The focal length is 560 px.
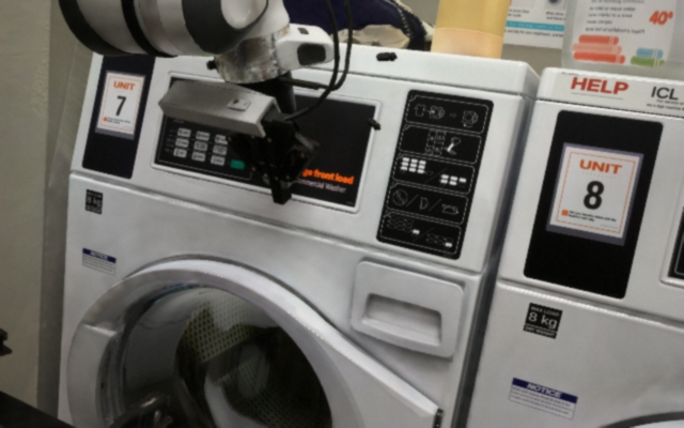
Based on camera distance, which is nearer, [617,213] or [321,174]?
[617,213]

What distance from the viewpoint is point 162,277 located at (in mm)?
814

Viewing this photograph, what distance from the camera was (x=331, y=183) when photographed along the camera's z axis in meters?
0.744

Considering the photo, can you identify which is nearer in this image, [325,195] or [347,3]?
[347,3]

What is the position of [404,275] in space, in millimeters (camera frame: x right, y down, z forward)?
(77, 76, 692)

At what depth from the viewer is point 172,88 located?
1.979 feet

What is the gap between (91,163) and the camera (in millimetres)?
904

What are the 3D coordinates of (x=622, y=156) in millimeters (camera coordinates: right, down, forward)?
(308, -63, 618)

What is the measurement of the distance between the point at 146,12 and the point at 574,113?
0.462 m

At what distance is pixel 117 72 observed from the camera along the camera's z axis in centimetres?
89.2

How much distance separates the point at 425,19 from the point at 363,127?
864mm

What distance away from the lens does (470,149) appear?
0.678m

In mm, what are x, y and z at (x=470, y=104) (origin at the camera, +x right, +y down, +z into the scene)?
(156, -132, 680)

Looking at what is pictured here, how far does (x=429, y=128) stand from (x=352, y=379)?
12.97 inches

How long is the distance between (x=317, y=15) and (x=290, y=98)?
1.417ft

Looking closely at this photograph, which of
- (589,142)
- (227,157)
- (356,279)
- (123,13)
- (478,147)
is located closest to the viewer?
(123,13)

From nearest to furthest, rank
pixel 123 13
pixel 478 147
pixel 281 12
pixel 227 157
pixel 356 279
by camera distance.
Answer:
pixel 123 13, pixel 281 12, pixel 478 147, pixel 356 279, pixel 227 157

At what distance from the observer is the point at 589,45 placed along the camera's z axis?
667 mm

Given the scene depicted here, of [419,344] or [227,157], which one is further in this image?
[227,157]

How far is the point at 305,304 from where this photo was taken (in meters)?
0.769

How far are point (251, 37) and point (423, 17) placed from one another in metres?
1.014

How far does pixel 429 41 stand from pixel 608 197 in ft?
1.505

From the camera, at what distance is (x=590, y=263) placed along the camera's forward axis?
0.626 m
